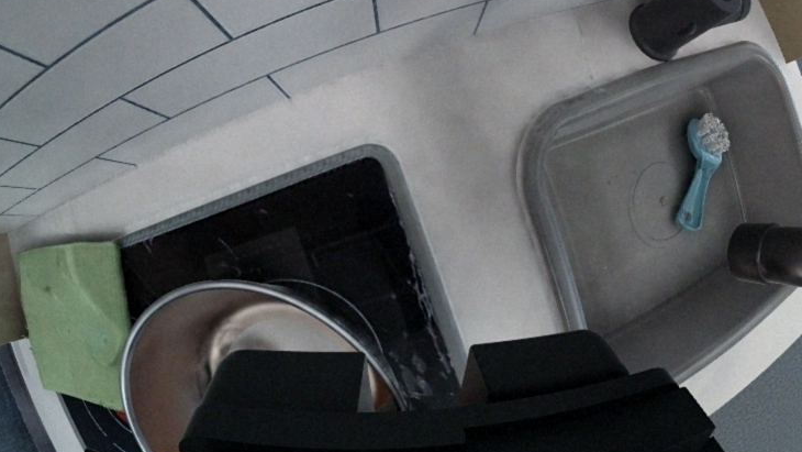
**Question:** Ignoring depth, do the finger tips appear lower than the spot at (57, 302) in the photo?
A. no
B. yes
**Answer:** B. yes

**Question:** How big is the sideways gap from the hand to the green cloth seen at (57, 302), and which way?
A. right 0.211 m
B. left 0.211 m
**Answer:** B. left 0.211 m

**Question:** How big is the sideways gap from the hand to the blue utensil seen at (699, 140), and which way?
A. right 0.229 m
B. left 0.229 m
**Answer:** A. right 0.229 m

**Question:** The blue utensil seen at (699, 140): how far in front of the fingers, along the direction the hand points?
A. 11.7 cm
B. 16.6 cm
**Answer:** A. 11.7 cm

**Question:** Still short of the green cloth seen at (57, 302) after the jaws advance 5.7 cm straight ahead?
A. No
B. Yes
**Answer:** A. No

